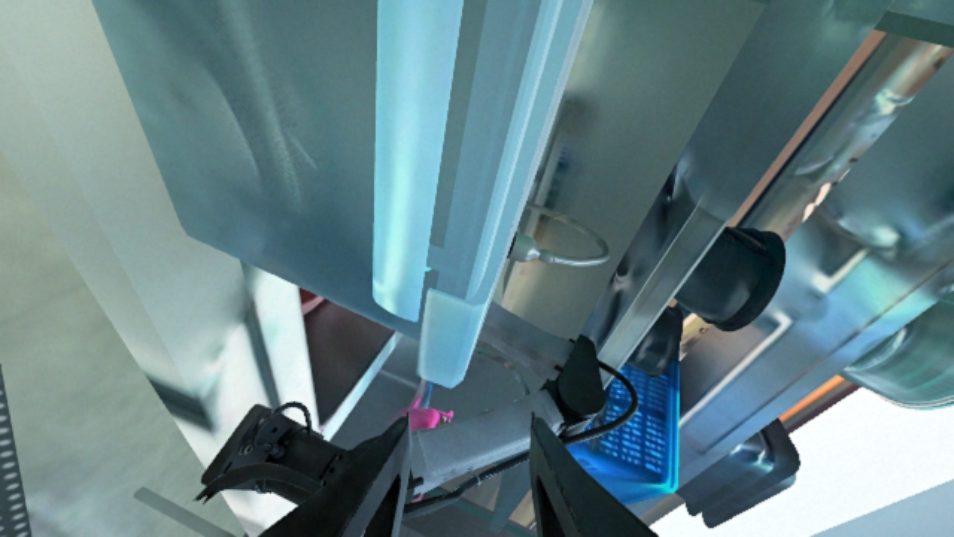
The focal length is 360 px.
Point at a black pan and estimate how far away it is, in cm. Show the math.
Position in the image: (746, 312)
Endpoints: (733, 330), (780, 237)
Size in pixels = sqrt((780 - 733)^2 + (330 - 237)^2) = 104 px
True size: about 17.0 cm
Distance from the camera = focal length * true size / size in pixels = 360 * 17.0 / 104 = 58.8 cm
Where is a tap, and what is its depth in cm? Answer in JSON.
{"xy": [523, 246], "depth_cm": 52.5}
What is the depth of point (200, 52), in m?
0.130
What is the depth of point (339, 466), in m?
0.356
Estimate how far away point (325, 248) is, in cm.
16.7
